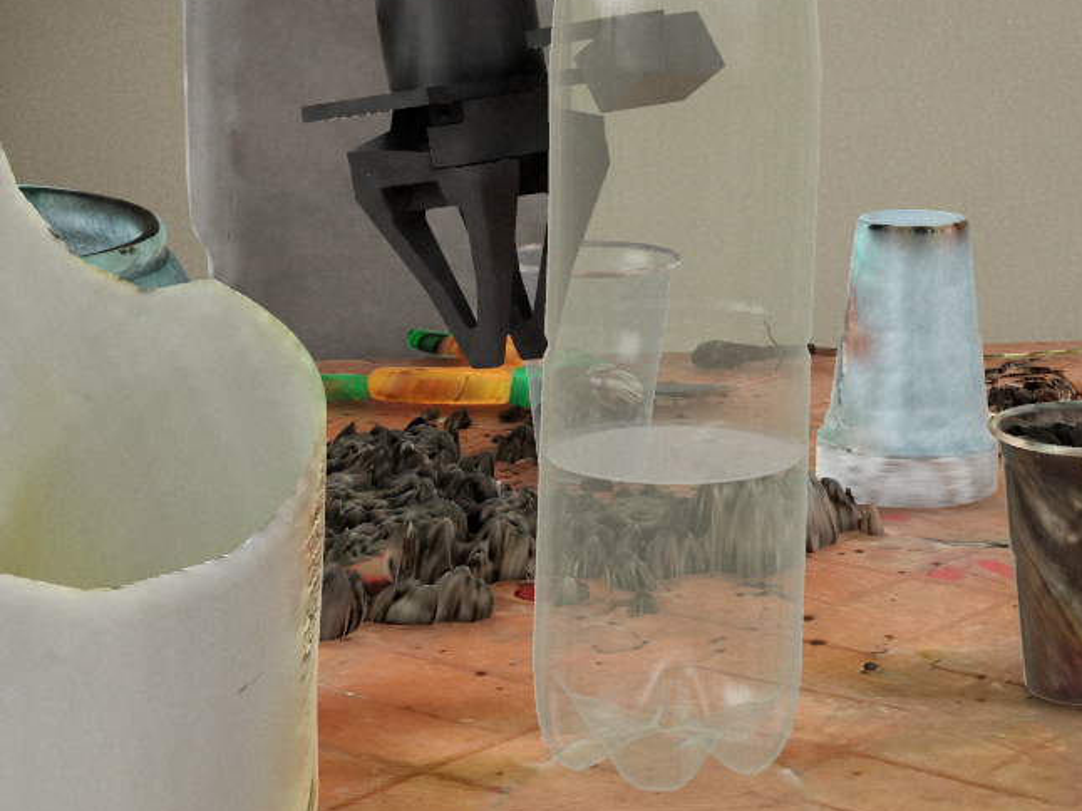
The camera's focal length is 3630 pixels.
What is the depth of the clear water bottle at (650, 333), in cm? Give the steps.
Actual size ~ 7.9 cm
Endpoints: (544, 331), (808, 338)
Size in pixels = sqrt((808 - 544)**2 + (338 - 331)**2) = 264 px
Distance = focal length * actual size / size in pixels = 3630 * 7.9 / 264 = 108.6 cm
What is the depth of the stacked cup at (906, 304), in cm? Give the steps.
Actual size ~ 10.1 cm
Endpoints: (906, 209), (906, 459)
Size in pixels = 459 - 209 = 250 px
Distance = focal length * actual size / size in pixels = 3630 * 10.1 / 250 = 146.7 cm
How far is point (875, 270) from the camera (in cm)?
143.5
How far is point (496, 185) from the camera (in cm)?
125.9
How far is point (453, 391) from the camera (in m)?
1.598
